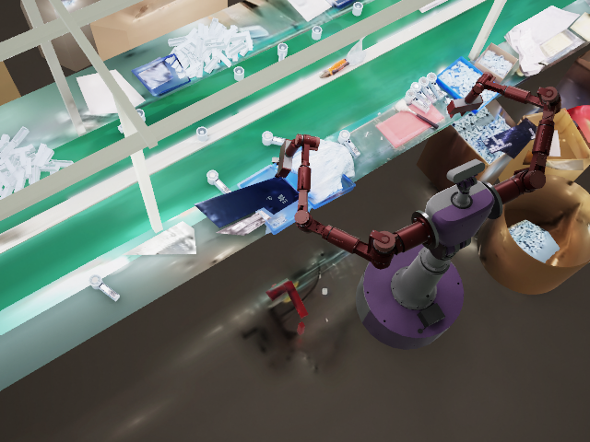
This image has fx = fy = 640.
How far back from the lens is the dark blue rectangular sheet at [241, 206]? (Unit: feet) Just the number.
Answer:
10.2
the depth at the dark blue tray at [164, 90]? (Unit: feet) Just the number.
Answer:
11.1
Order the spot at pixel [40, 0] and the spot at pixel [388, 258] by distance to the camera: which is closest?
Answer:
spot at pixel [388, 258]
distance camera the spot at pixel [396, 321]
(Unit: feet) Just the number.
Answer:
11.3
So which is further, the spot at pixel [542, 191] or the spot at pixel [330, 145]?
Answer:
spot at pixel [542, 191]
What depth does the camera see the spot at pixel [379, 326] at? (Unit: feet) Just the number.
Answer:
11.4
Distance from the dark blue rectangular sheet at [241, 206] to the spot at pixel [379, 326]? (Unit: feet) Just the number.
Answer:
3.4
